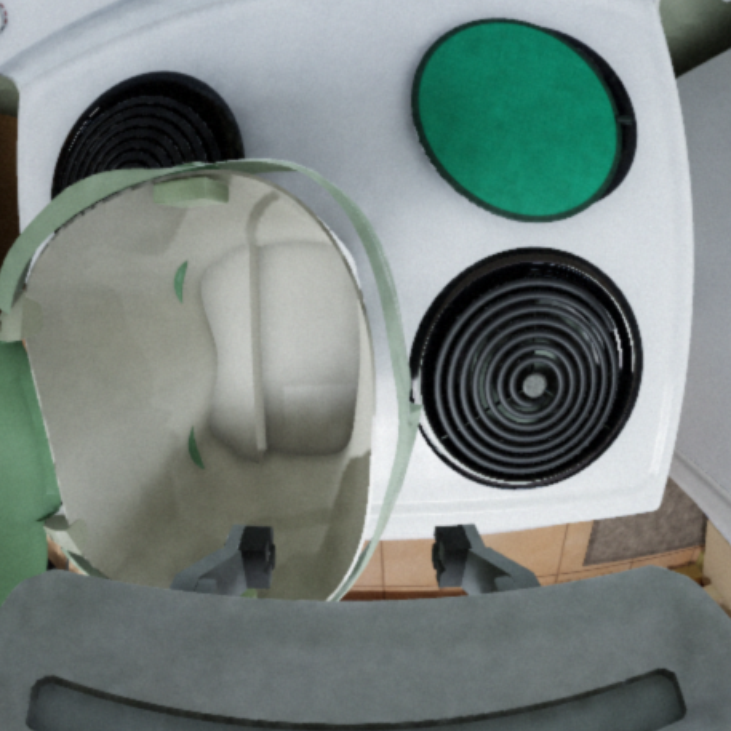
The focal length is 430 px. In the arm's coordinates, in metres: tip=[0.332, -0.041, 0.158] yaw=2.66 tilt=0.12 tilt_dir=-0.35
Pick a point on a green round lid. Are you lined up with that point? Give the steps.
Green round lid: at (490, 85)
Where the gripper would land: (369, 449)
Error right in the picture ≈ 0.090 m
Error up in the picture ≈ 0.255 m
Picture right, in the arm's axes = (cos(yaw), sin(yaw)) = (cos(2.66), sin(2.66)) = (-0.886, 0.463)
Picture up, in the arm's axes = (-sin(yaw), cos(yaw)) = (-0.463, -0.886)
Move = error right × picture right + error up × picture up = 0.090 × (-0.886, 0.463) + 0.255 × (-0.463, -0.886) = (-0.198, -0.184) m
New position = tip + move = (0.332, -0.041) + (-0.198, -0.184) = (0.134, -0.225) m
Length of the move = √((-0.198)² + (-0.184)²) = 0.270 m
Lined up (within 0.02 m)? 0.270 ≥ 0.02, so no
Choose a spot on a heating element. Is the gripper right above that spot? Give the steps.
Heating element: at (538, 381)
Where the gripper would land: (369, 449)
Error right in the picture ≈ 0.148 m
Error up in the picture ≈ -0.009 m, after correcting for the viewing angle (in raw pixels, the point is above the landing spot)
Picture right, in the arm's axes = (cos(yaw), sin(yaw)) = (cos(2.66), sin(2.66)) = (-0.886, 0.463)
Picture up, in the arm's axes = (-sin(yaw), cos(yaw)) = (-0.463, -0.886)
Move = error right × picture right + error up × picture up = 0.148 × (-0.886, 0.463) + (-0.009) × (-0.463, -0.886) = (-0.127, 0.076) m
New position = tip + move = (0.332, -0.041) + (-0.127, 0.076) = (0.205, 0.035) m
Length of the move = √((-0.127)² + 0.076²) = 0.148 m
Lined up (within 0.02 m)? 0.148 ≥ 0.02, so no
